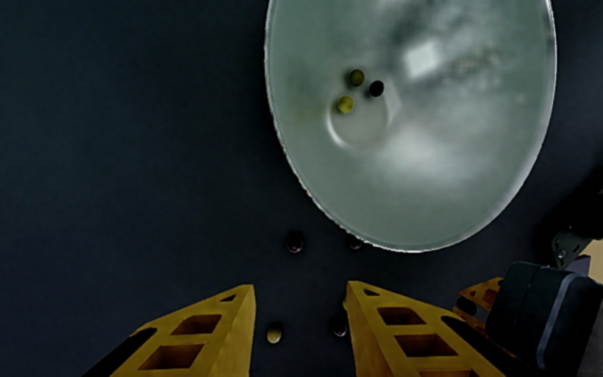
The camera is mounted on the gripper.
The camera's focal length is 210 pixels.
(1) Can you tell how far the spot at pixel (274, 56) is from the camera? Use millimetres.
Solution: 127 millimetres
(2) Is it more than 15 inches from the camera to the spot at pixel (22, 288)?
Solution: No
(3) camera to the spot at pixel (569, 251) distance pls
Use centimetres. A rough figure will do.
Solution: 32 centimetres
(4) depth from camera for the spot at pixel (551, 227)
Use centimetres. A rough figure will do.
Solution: 31 centimetres
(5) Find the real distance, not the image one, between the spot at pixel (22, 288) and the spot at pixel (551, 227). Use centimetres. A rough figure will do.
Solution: 59 centimetres
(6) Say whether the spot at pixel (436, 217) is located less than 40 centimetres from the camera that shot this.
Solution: Yes
